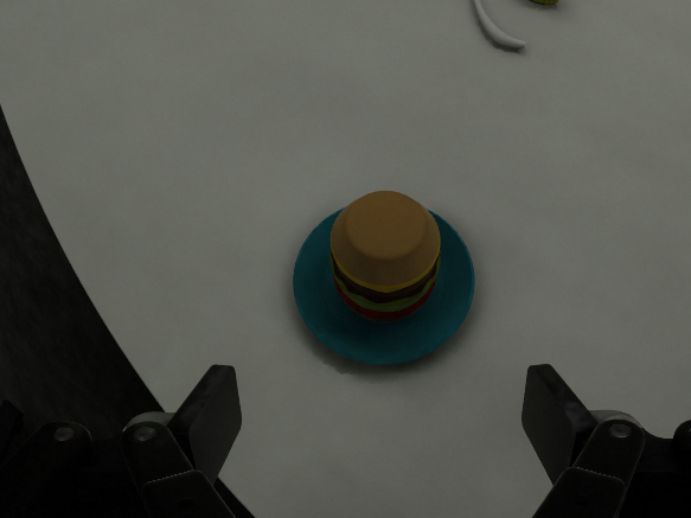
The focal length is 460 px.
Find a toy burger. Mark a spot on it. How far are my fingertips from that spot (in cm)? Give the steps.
Where the fingertips would meet: pixel (381, 378), depth ≈ 13.7 cm
Toy burger: pixel (373, 238), depth ≈ 18.9 cm
Forward = object depth - fingertip depth = 18.9 - 13.7 = 5.2 cm
Right of the fingertips ≈ -0.3 cm
Down from the fingertips ≈ -4.1 cm
Straight-line distance = √(forward² + right² + down²) = √(5.2² + (-0.3)² + (-4.1)²) = 6.6 cm
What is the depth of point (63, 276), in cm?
110.8
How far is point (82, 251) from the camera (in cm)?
25.6
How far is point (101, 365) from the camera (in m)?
0.973
